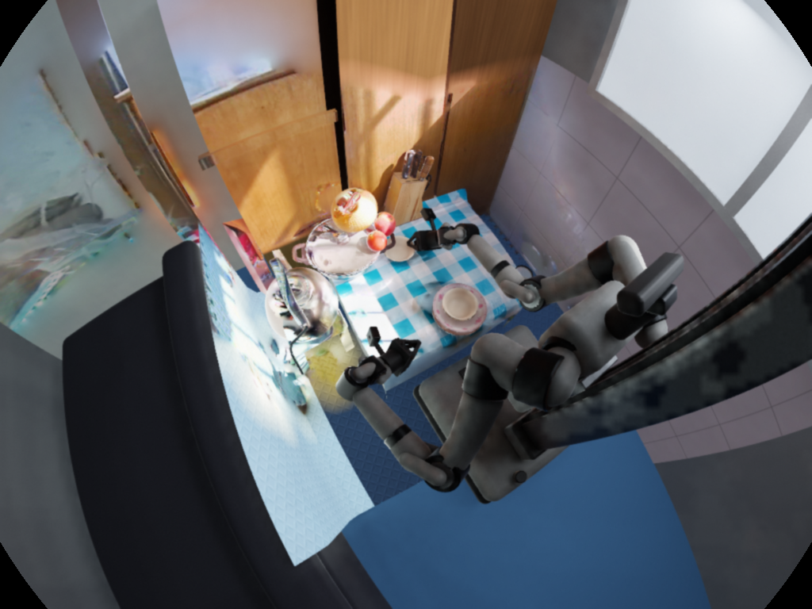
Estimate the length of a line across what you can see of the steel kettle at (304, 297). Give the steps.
Actual size ≈ 23.5 cm
Opposite edges: (266, 293), (338, 302)
Size in pixels = √((338 − 266)² + (302 − 293)²) = 73 px
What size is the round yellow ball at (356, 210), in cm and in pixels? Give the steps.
Actual size ≈ 14.9 cm
Opposite edges: (331, 210), (377, 210)
Size in pixels = 377 − 331 = 46 px
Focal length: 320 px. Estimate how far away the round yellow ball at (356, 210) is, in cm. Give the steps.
Depth = focal length × actual size / size in pixels = 320 × 14.9 / 46 = 103.7 cm
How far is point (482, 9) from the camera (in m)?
0.62
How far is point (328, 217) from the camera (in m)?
1.13
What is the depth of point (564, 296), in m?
0.72
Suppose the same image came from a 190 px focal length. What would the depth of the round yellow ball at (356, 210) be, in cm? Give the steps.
Depth = focal length × actual size / size in pixels = 190 × 14.9 / 46 = 61.5 cm
